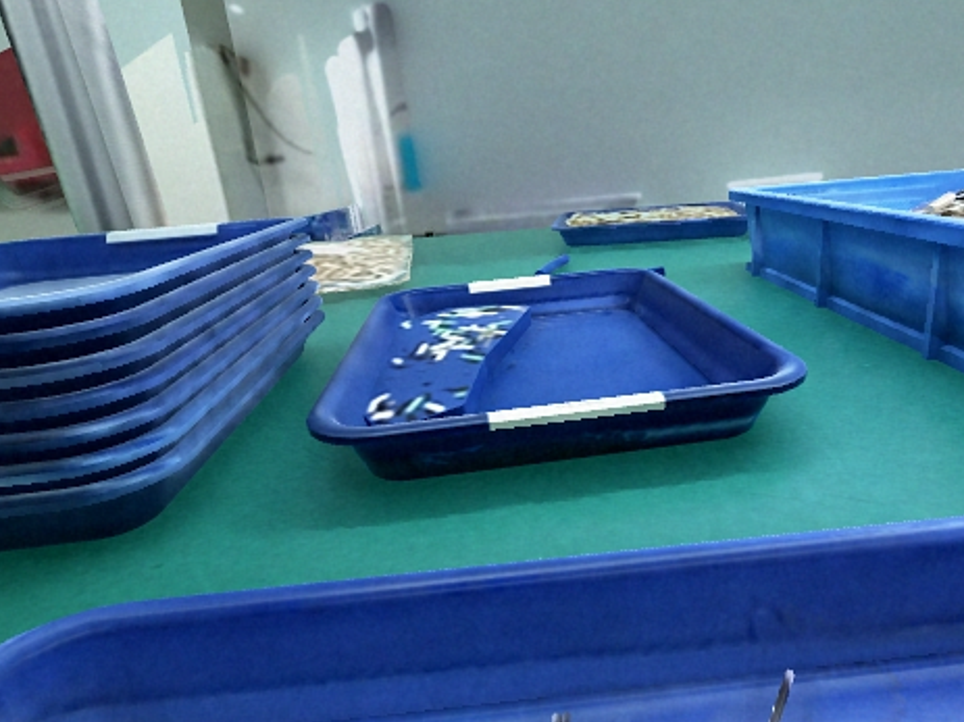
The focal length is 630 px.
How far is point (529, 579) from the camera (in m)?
0.12
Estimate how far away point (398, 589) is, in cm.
12.0
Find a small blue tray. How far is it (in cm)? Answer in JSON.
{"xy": [704, 369], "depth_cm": 27.3}
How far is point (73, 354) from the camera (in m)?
0.17
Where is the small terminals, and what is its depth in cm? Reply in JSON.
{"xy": [471, 342], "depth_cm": 31.1}
